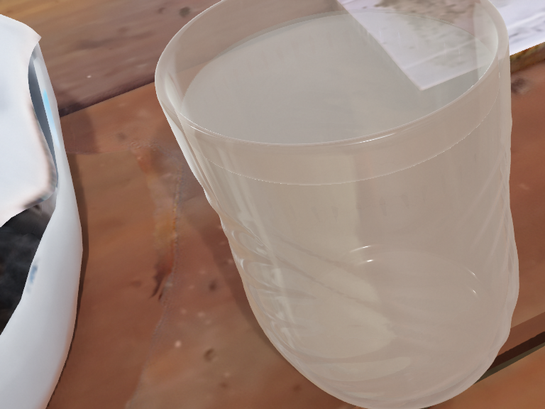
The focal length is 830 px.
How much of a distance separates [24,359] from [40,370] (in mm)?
14

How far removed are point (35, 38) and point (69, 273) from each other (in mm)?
77

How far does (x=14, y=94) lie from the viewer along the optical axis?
0.820ft

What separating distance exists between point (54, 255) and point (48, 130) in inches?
3.71

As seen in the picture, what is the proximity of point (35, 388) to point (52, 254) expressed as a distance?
40 millimetres

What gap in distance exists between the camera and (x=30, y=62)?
322 millimetres

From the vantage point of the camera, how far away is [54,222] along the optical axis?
257mm

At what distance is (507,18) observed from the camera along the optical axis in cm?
40.9

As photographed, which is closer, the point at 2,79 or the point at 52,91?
the point at 2,79

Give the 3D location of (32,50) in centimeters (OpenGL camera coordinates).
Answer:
(-8.0, 5.1, -27.7)

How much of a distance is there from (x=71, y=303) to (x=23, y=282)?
52 millimetres

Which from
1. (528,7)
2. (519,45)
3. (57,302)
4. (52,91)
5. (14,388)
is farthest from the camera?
(528,7)

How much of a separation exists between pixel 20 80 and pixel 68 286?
6.9 cm

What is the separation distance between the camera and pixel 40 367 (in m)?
0.249

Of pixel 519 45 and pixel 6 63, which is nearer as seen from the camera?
pixel 6 63

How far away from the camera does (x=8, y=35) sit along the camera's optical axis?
260 millimetres

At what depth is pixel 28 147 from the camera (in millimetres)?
247

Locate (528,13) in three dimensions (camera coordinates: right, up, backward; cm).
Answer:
(12.6, 9.4, -40.9)

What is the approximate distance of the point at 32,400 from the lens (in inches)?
9.80

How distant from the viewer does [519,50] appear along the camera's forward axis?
38.4cm

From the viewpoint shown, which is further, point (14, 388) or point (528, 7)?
point (528, 7)

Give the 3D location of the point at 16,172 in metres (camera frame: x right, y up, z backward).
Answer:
(-0.074, 0.009, -0.240)

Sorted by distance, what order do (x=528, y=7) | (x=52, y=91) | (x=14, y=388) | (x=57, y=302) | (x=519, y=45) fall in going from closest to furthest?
(x=14, y=388) → (x=57, y=302) → (x=52, y=91) → (x=519, y=45) → (x=528, y=7)
